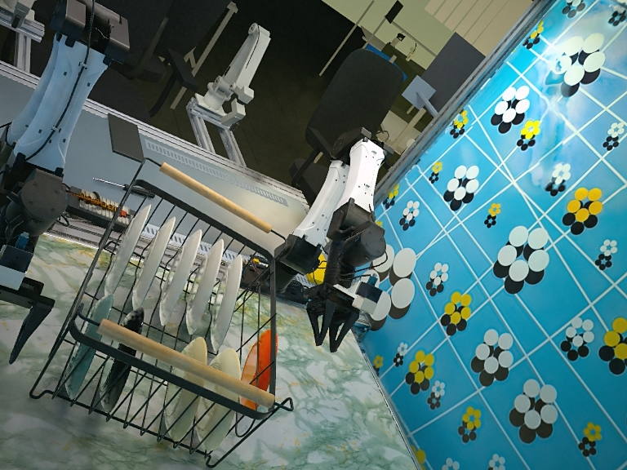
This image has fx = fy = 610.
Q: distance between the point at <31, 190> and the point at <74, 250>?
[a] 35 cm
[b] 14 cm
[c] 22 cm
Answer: a
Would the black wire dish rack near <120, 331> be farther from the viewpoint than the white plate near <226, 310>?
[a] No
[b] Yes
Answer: a
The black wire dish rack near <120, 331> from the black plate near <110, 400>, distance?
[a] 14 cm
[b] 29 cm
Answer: a
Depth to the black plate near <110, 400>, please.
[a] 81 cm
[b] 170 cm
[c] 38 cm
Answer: a
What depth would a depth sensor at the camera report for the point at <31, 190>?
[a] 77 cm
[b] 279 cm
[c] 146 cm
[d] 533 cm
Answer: a
